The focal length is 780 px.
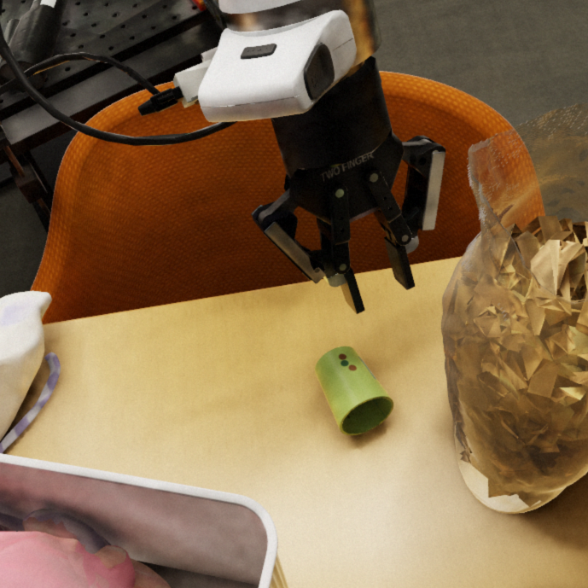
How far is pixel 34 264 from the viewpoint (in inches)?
67.70

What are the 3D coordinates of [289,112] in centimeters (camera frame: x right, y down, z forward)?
(-0.2, -9.5, 40.7)

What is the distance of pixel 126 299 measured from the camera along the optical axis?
2.942ft

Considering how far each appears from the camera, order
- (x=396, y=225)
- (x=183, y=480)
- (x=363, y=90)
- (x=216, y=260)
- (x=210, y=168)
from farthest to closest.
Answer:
(x=216, y=260)
(x=210, y=168)
(x=183, y=480)
(x=396, y=225)
(x=363, y=90)

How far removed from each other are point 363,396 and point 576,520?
0.552ft

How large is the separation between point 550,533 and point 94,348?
15.43 inches

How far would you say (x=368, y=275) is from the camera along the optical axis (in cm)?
67.6

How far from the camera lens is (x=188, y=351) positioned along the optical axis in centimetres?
65.9

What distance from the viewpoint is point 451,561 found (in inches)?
21.09

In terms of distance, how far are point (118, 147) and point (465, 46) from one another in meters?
1.347

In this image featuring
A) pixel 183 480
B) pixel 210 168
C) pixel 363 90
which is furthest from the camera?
pixel 210 168

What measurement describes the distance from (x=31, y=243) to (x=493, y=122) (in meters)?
1.298

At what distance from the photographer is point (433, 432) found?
589mm

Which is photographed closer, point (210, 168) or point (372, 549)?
point (372, 549)

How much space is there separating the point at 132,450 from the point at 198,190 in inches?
13.16

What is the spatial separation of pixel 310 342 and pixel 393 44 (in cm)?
149.0

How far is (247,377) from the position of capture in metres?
0.637

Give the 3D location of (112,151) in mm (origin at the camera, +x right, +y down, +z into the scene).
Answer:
(-188, -148, 805)

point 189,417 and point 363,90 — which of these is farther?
point 189,417

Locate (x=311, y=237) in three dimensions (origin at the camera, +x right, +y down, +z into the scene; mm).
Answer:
(20, -64, 886)

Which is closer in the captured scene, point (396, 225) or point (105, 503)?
point (105, 503)

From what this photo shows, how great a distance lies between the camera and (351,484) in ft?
1.889

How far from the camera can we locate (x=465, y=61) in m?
1.888
